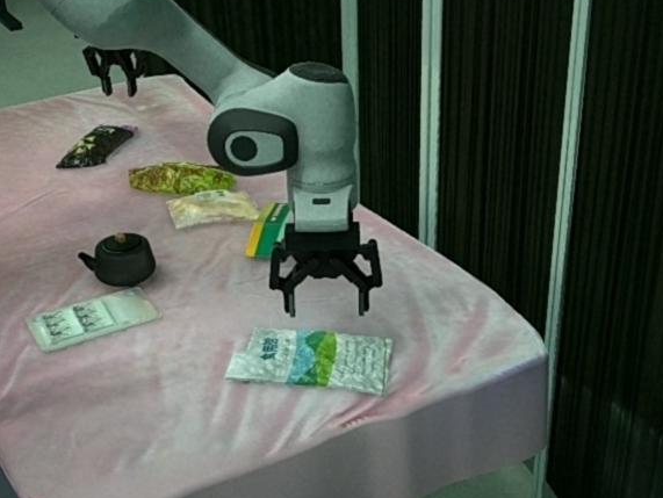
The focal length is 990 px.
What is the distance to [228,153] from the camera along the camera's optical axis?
3.834 ft

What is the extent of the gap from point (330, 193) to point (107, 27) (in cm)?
32.2

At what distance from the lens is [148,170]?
186.8 centimetres

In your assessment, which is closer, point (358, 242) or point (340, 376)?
point (358, 242)

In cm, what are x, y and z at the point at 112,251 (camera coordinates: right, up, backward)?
(-34.0, -0.4, -152.9)

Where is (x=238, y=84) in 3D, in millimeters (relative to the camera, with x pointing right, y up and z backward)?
(-116, 206, -1233)

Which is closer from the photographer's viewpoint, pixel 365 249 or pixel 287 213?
pixel 365 249

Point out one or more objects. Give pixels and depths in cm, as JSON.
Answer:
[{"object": "black pot", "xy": [124, 265], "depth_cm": 152.3}]

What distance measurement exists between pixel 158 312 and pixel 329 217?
417 mm

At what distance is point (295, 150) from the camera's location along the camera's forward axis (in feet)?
3.837

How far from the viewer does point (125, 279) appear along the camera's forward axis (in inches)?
60.23

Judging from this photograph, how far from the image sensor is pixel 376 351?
1.352m

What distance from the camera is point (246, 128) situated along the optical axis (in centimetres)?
114.9

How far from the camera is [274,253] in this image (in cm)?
126.9

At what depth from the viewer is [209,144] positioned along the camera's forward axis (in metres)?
1.181

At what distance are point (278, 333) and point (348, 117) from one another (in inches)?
14.45

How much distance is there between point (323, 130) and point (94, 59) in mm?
1076

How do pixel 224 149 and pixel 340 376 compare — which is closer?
pixel 224 149
